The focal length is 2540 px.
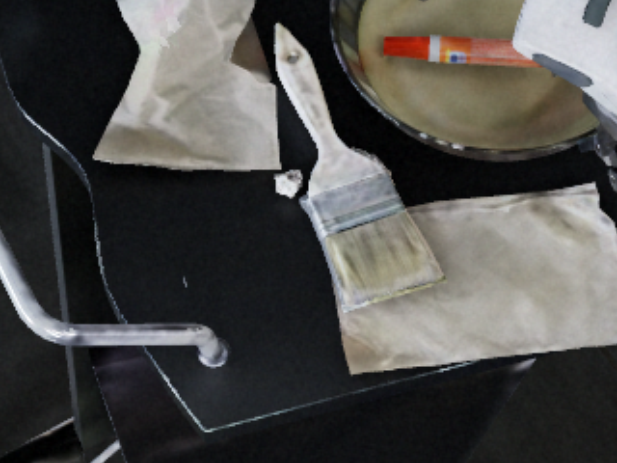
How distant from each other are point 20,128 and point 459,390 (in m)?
0.891

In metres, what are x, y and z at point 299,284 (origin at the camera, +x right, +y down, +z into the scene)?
(-0.005, 0.031, 1.489)

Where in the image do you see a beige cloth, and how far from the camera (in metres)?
(209, 83), 1.551 metres

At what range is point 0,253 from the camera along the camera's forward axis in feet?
4.591

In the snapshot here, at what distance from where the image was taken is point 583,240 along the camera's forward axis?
1.494 metres

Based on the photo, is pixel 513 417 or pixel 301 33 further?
pixel 513 417

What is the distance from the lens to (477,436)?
1.688 m

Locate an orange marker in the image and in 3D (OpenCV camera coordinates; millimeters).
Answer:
[473,51], at (100, -109, 1535)

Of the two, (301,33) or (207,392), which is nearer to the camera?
(207,392)

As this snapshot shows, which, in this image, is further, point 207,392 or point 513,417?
point 513,417

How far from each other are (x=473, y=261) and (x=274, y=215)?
0.122 meters

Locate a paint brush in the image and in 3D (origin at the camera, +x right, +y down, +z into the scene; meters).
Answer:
(369, 226), at (0.036, -0.003, 1.490)

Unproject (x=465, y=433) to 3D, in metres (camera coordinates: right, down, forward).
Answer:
(0.104, 0.133, 1.679)

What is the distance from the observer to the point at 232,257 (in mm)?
1499

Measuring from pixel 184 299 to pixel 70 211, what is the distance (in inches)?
14.55

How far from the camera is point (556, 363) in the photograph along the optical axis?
227.4cm

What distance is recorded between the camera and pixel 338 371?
57.42 inches

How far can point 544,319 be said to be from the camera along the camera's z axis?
147.0 cm

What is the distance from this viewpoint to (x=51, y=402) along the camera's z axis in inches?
88.86

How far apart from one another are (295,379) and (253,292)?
0.206ft
